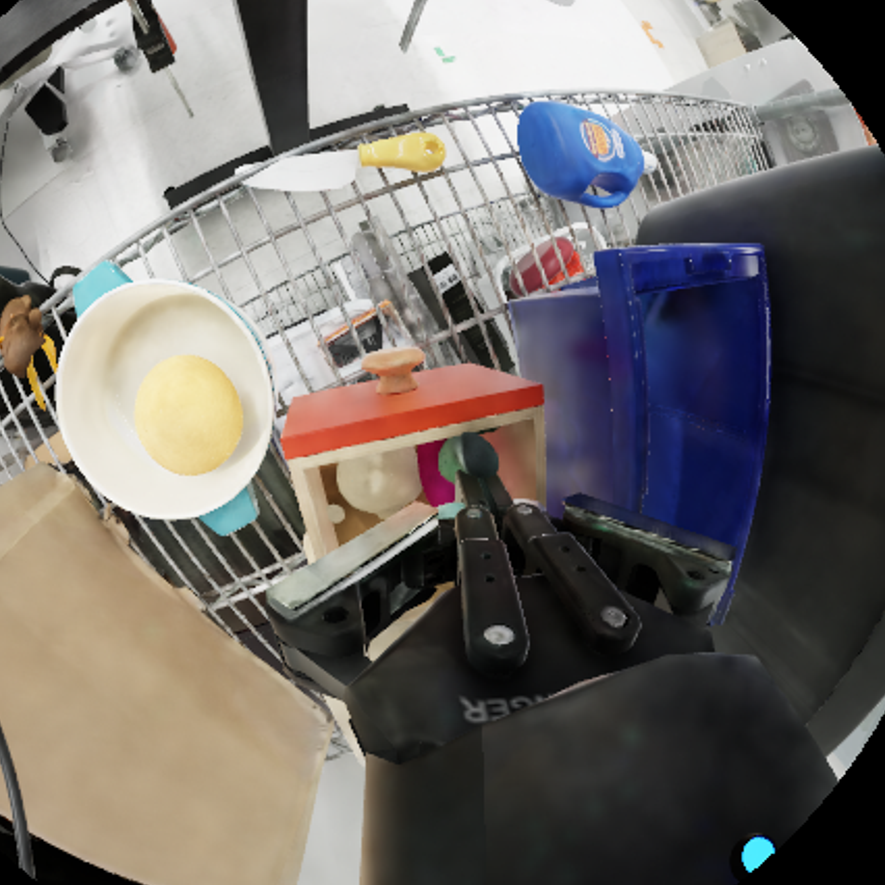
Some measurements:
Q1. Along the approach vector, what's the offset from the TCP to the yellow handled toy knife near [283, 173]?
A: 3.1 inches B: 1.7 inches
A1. A

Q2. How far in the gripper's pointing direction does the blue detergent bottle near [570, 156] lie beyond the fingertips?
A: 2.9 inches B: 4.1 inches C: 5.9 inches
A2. A

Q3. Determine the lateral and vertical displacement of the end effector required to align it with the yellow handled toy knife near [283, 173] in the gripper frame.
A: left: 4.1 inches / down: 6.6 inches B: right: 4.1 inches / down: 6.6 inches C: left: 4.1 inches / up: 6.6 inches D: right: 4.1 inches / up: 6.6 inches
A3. C

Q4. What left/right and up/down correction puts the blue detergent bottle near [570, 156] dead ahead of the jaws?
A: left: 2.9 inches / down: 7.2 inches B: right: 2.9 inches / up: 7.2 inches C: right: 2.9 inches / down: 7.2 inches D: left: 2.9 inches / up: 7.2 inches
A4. B

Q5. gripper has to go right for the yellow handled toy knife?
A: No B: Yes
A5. A

